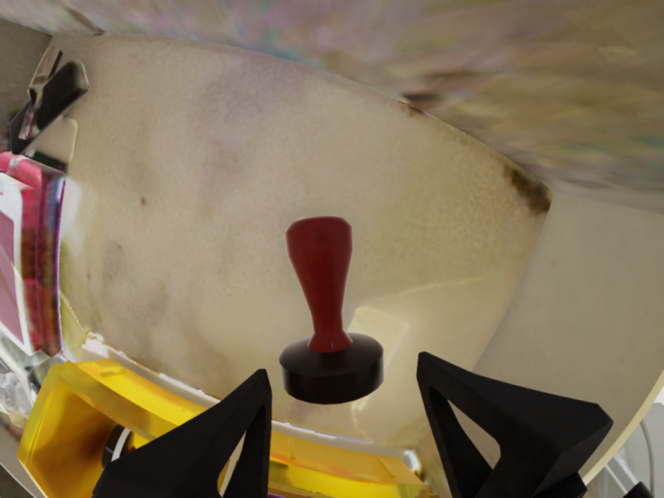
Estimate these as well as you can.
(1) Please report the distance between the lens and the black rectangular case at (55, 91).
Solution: 9.6 centimeters.
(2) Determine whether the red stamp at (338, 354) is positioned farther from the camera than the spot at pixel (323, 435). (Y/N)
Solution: N.
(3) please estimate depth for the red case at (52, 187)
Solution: 10.9 centimeters.
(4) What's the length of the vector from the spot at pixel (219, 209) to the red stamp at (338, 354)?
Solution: 8.2 centimeters.
